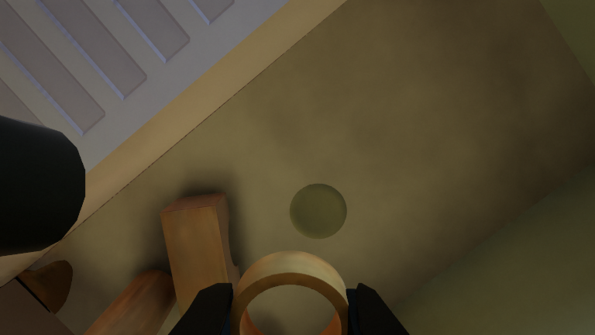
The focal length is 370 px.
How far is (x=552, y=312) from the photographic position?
0.507ft

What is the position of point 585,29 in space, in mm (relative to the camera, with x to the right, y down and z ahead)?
(146, -70, 186)

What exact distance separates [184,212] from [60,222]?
153 mm

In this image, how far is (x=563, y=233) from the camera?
0.608 ft

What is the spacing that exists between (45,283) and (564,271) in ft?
0.923

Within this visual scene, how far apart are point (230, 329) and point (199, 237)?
0.261 feet

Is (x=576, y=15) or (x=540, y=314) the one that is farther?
(x=576, y=15)

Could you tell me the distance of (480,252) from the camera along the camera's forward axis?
0.708 feet

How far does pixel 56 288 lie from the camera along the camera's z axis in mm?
224

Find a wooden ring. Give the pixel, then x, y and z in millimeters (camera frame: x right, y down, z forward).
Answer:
[299,263], at (1, 31, 118)

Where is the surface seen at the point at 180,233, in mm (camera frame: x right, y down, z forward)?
(-60, 34, 188)

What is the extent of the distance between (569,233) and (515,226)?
0.105 ft

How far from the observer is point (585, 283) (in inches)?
6.13

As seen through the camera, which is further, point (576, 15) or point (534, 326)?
point (576, 15)

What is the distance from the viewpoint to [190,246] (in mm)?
189

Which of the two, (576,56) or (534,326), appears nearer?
(534,326)

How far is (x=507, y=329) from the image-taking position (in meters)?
0.162

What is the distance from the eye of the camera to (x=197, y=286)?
0.633ft
